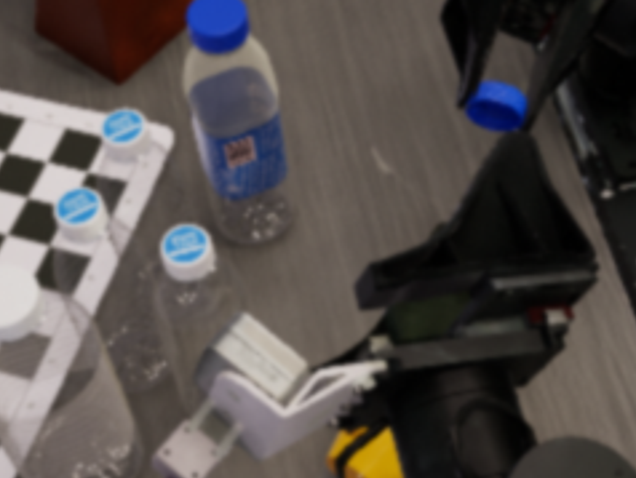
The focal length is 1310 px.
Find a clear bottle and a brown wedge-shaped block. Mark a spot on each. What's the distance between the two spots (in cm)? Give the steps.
Clear bottle: at (236, 113), depth ~ 87.8 cm
Brown wedge-shaped block: at (100, 22), depth ~ 107.1 cm
Difference across the image ~ 15.7 cm
Depth difference = 107.1 - 87.8 = 19.3 cm
Straight-line distance = sqrt(difference across the image**2 + depth difference**2) = sqrt(15.7**2 + 19.3**2) = 24.9 cm
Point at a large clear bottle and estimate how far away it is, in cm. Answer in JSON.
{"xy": [57, 449], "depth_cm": 81.2}
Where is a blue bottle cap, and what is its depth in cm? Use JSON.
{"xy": [501, 108], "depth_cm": 70.4}
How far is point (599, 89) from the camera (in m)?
1.04
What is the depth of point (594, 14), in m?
0.69
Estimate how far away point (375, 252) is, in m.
1.01
